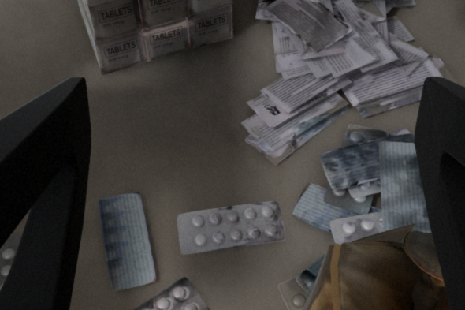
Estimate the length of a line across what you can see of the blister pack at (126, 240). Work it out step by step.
Real size: about 3.3 cm
Edges: (104, 245), (148, 236)
Apparent size = sqrt((148 - 104)^2 + (245 - 236)^2) = 45 px
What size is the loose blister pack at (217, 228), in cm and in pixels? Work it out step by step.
Real size: about 7.9 cm
Edges: (178, 234), (282, 219)
Apparent size = sqrt((282 - 178)^2 + (234 - 219)^2) = 105 px
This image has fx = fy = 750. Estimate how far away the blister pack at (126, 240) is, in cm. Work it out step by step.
Distance from the camera = focal length * real size / apparent size = 750 * 3.3 / 45 = 55.0 cm
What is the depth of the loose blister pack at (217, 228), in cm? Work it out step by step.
Distance from the camera = focal length * real size / apparent size = 750 * 7.9 / 105 = 56.4 cm
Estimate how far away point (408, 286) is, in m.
0.217
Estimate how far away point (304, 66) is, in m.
0.646
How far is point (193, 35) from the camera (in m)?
0.677
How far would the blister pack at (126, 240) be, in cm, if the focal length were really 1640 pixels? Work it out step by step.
Distance from the camera = focal length * real size / apparent size = 1640 * 3.3 / 45 = 120.3 cm
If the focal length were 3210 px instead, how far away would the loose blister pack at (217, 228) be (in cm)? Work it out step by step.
Distance from the camera = focal length * real size / apparent size = 3210 * 7.9 / 105 = 241.5 cm
